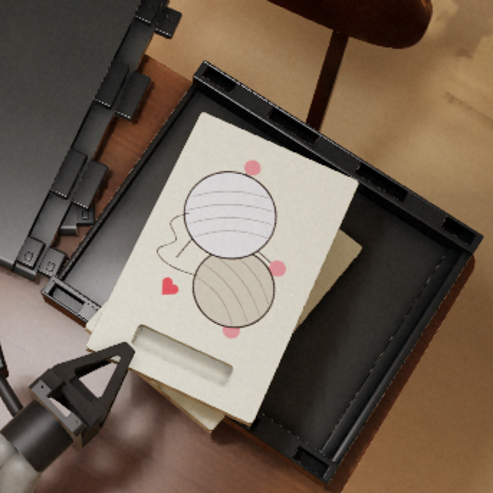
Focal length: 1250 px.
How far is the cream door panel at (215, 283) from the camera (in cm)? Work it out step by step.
True size ≈ 27.4 cm
Endpoints: (167, 387), (279, 146)
Size in the image = √((279 − 167)² + (387 − 146)²) = 266 px
Depth = focal length × true size ÷ size in the image = 1250 × 27.4 ÷ 266 = 128.8 cm
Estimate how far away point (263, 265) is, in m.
1.232
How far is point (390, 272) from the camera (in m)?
1.408
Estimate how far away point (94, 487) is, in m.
1.376
